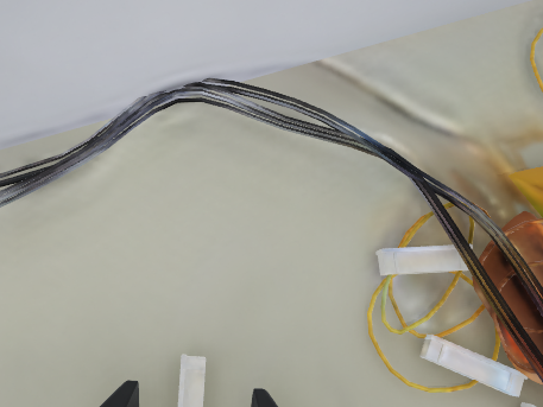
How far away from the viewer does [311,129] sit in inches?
6.03

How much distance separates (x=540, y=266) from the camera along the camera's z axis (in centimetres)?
15.1

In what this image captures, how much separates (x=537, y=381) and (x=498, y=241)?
0.146 feet

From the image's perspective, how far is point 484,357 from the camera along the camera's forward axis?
0.460 feet

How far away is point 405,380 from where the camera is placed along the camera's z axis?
0.137 m

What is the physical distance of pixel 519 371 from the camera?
14.1 centimetres

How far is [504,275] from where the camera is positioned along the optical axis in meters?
0.148

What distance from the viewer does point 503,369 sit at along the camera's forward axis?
5.53 inches

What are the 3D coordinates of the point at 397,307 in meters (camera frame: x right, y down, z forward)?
(0.040, 0.034, 0.144)

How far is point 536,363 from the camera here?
13.6 cm

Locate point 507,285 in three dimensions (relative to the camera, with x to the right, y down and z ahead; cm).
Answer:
(7.4, 2.7, 14.6)

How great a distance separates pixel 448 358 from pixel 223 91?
0.370 ft

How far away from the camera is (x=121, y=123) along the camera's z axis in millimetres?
142

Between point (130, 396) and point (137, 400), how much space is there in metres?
0.011

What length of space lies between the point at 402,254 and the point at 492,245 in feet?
0.097

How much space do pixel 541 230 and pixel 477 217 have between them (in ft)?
0.084

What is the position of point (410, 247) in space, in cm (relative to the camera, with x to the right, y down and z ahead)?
(4.4, 1.5, 14.7)
